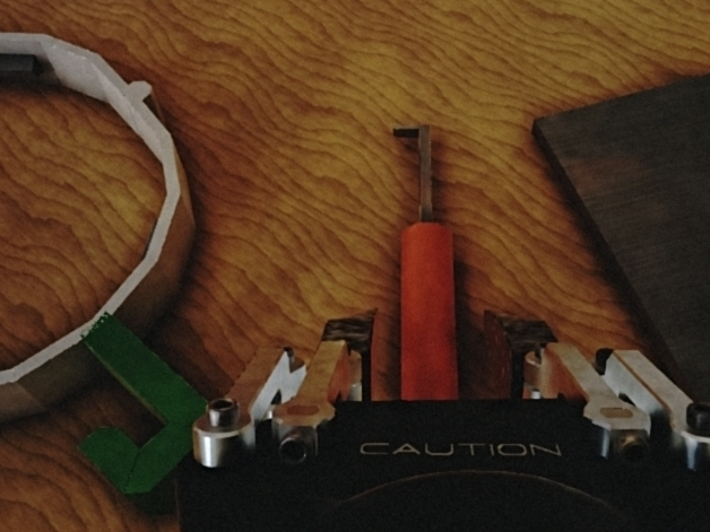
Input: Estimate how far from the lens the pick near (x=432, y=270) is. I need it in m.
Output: About 0.239 meters
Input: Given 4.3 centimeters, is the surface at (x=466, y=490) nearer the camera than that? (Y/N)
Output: N
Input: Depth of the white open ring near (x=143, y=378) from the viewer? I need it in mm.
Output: About 216 millimeters
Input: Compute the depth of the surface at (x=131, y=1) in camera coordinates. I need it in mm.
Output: About 343 millimeters
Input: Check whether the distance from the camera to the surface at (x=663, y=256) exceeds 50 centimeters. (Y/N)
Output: N
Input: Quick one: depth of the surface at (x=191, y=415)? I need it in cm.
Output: About 21.0 centimeters
